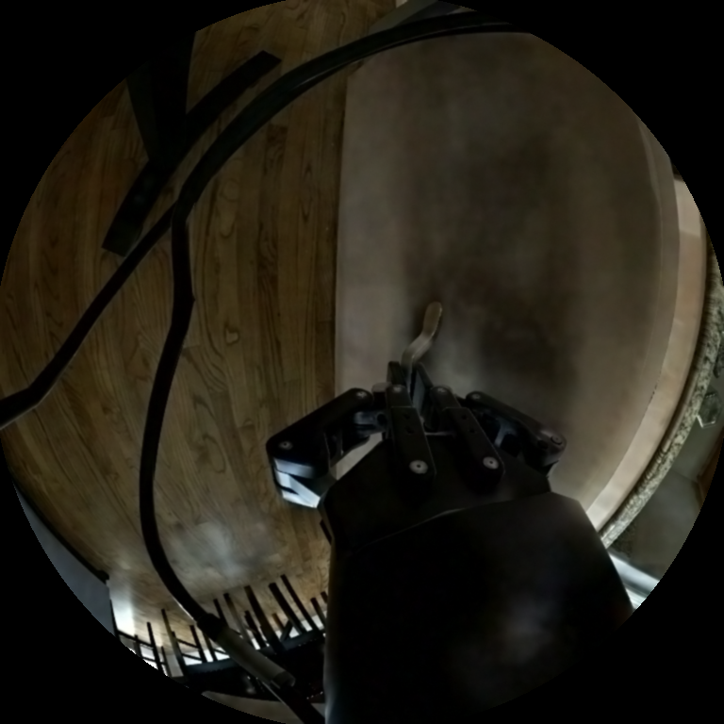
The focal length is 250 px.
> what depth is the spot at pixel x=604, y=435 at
8 centimetres
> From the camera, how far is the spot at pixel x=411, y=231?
16 centimetres
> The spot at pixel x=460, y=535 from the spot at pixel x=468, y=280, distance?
13 centimetres
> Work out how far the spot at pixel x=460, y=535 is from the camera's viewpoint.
3 centimetres
